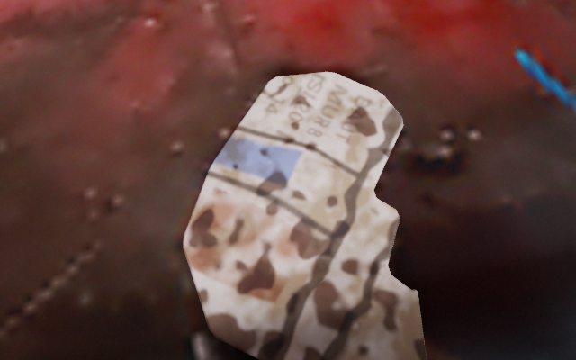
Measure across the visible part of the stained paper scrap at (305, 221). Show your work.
Real size: about 7.4 cm
Edge pixels: (183, 234), (397, 213)
Apparent size = sqrt((397 - 183)^2 + (234 - 213)^2) = 215 px
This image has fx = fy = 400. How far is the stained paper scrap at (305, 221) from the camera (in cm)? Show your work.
Depth = focal length * real size / apparent size = 400 * 7.4 / 215 = 13.8 cm
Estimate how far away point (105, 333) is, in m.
0.134
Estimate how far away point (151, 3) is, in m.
0.178
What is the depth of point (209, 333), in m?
0.132
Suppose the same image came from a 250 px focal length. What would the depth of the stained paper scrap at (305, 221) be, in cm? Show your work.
Depth = focal length * real size / apparent size = 250 * 7.4 / 215 = 8.6 cm
